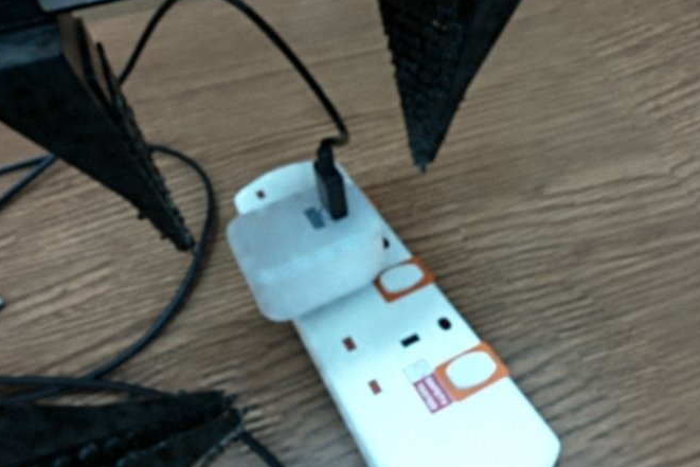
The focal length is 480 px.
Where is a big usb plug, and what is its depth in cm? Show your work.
Position in the image: (337, 197)
Edge pixels: (323, 149), (337, 220)
Span in the image = √((337 − 323)² + (220 − 149)²) = 72 px
Physical span ≈ 2.9 cm
Depth = focal length × physical span / span in the image = 480 × 2.9 / 72 = 19.3 cm
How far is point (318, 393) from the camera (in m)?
0.215
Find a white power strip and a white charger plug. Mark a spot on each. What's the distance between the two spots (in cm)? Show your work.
White power strip: pixel (369, 339), depth ≈ 19.6 cm
White charger plug: pixel (279, 241), depth ≈ 18.7 cm
Difference in the image plane ≈ 5.2 cm
Depth difference = 19.6 − 18.7 = 0.9 cm
Total distance = √(difference in the image plane² + depth difference²) = √(5.2² + 0.9²) = 5.3 cm
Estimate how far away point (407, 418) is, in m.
0.175
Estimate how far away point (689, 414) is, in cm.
20.0
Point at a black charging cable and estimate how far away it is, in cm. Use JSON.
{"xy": [59, 383], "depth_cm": 21.6}
